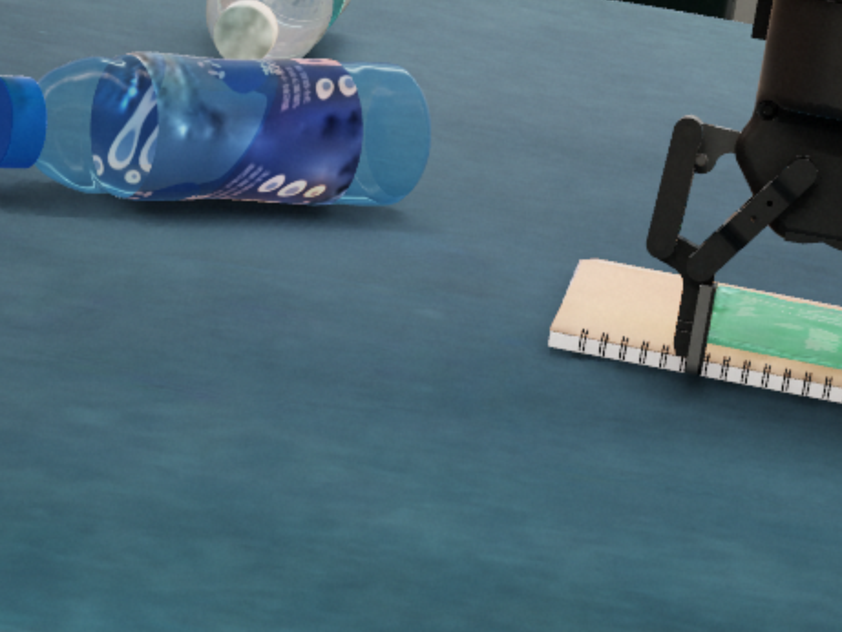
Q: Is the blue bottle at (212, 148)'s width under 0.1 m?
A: Yes.
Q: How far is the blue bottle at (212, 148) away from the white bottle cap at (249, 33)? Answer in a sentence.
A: The direct distance between the blue bottle at (212, 148) and the white bottle cap at (249, 33) works out to 0.3 m.
